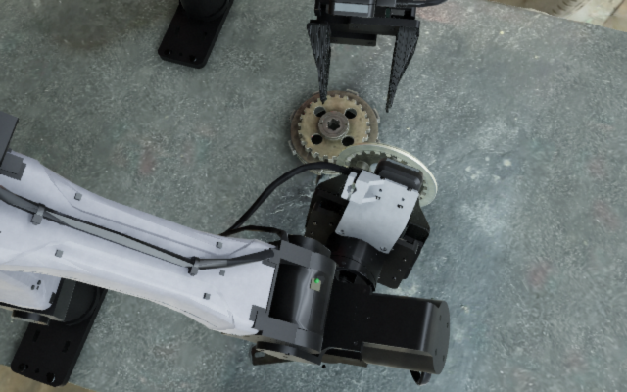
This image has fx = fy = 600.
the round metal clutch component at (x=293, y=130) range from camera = 0.76 m.
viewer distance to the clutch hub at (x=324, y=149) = 0.73 m.
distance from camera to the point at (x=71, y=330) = 0.70 m.
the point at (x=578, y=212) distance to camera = 0.71 m.
